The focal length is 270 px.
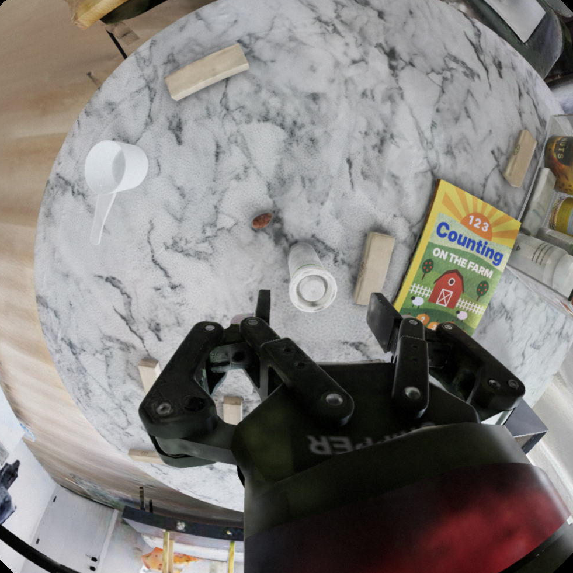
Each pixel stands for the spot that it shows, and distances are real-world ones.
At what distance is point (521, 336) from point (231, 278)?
47.2 cm

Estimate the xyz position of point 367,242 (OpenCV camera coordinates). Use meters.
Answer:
(0.081, -0.043, 0.261)

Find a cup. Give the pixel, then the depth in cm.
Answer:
(130, 171), 19.1 cm

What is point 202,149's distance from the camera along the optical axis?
0.22m

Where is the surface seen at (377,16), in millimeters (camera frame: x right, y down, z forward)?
(94, -274, 169)

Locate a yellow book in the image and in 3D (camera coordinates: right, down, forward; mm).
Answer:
[455, 288], at (199, 3, 280)

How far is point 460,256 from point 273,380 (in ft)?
0.89

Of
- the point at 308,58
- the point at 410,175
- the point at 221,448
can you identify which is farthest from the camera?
the point at 410,175

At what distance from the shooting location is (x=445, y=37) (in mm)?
173

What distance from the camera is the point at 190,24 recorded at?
167 mm

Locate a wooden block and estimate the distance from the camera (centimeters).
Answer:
(383,242), 25.2 centimeters

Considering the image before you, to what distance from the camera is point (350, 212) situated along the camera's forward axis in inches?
10.00

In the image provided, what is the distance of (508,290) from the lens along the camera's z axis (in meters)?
0.30

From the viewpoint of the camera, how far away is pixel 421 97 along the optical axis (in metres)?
0.21

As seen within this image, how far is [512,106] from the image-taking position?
0.20 m

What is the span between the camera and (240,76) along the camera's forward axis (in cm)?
19.7

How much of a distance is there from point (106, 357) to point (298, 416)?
35.3cm

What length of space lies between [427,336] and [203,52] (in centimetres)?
29.3

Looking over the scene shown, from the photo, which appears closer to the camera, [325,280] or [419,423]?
[419,423]

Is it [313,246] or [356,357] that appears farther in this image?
[356,357]
